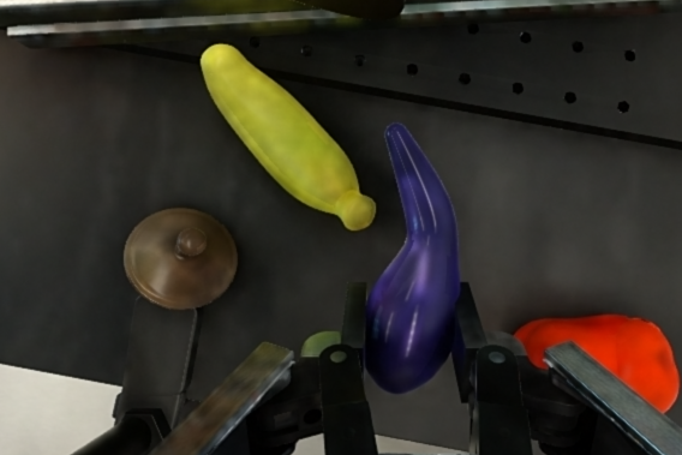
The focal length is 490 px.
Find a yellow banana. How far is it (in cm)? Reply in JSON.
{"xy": [295, 131], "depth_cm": 21.3}
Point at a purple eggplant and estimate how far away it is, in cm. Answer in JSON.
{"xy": [418, 342], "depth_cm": 15.6}
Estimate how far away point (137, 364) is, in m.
0.22
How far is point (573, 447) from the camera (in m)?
0.14
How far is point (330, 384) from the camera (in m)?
0.13
